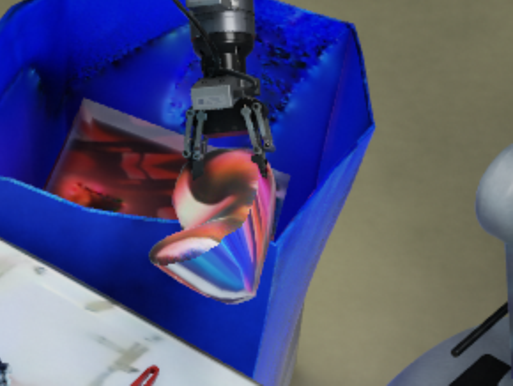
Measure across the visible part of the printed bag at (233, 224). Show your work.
True size ≈ 12.3 cm
Edge pixels: (171, 201), (270, 238)
Size in the image = √((270 − 171)² + (238 − 201)²) = 106 px
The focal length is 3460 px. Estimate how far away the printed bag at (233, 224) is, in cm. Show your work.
Distance = focal length × true size / size in the image = 3460 × 12.3 / 106 = 401.5 cm
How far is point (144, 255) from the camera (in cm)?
409.1
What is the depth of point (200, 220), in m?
3.890
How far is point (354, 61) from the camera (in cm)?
439.8
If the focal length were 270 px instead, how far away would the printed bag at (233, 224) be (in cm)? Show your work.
Distance = focal length × true size / size in the image = 270 × 12.3 / 106 = 31.3 cm
